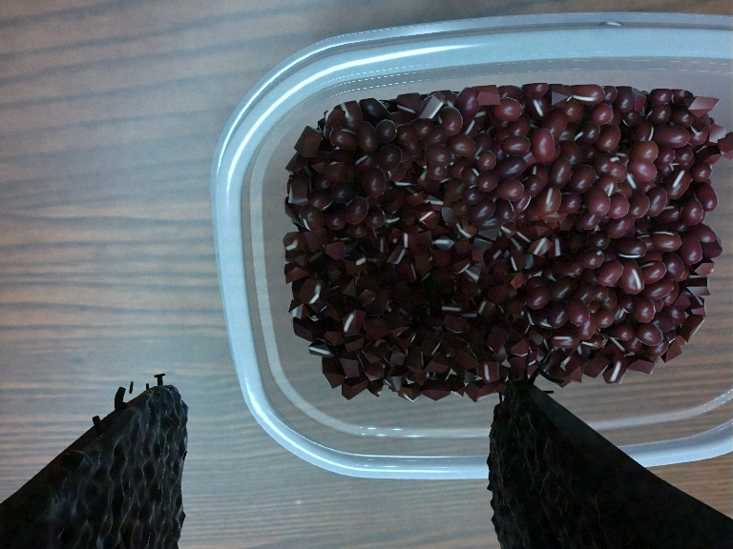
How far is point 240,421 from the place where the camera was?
241mm

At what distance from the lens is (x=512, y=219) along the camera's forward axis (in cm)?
16.7

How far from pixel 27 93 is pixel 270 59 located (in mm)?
82

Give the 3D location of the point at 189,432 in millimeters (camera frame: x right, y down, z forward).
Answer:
(-75, 67, 242)

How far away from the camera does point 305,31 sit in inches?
7.31

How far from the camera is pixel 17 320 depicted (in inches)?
8.67

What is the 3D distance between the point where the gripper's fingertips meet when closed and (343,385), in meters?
0.075

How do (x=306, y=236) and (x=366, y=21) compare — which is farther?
(x=366, y=21)

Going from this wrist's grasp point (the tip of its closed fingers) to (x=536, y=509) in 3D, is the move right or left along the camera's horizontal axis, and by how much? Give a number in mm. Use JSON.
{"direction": "right", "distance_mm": 28}

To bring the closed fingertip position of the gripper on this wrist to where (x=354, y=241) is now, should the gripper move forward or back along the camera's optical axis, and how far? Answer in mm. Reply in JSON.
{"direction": "forward", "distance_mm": 79}

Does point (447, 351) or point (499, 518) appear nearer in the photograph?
point (499, 518)

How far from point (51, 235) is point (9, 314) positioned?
0.038 metres

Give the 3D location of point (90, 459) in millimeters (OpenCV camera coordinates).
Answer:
(-30, 20, 63)

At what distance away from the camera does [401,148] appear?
0.168m

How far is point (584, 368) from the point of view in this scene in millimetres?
183

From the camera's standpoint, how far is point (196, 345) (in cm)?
22.7

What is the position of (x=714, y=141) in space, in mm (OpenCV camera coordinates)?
(101, -39, 166)

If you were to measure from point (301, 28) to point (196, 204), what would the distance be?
0.232 ft

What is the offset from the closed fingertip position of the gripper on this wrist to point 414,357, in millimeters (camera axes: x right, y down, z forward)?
(20, 1, 73)

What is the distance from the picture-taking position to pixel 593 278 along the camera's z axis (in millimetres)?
179

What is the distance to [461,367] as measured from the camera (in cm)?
18.0

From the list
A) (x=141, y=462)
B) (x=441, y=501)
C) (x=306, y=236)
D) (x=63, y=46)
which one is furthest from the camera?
(x=441, y=501)

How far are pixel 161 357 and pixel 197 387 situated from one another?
0.062ft

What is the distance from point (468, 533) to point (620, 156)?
0.616 ft

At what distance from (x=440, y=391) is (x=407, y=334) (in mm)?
21

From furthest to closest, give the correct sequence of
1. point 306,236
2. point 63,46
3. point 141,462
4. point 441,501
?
1. point 441,501
2. point 63,46
3. point 306,236
4. point 141,462
